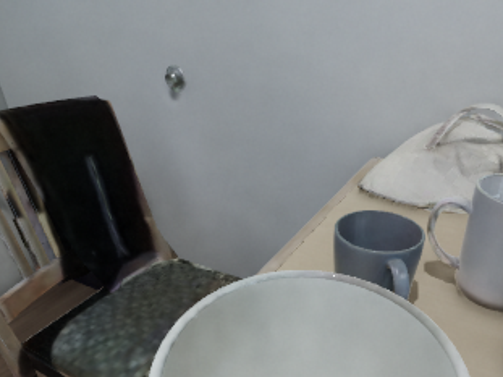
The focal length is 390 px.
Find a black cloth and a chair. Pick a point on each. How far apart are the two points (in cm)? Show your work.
Black cloth: at (89, 148), depth ≈ 89.8 cm
Chair: at (128, 317), depth ≈ 85.3 cm
Difference across the image ≈ 39.8 cm
Depth difference = 89.8 - 85.3 = 4.5 cm
Total distance = √(difference across the image² + depth difference²) = √(39.8² + 4.5²) = 40.1 cm
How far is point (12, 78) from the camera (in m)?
1.34
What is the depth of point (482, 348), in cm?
37.1
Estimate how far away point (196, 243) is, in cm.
127.0
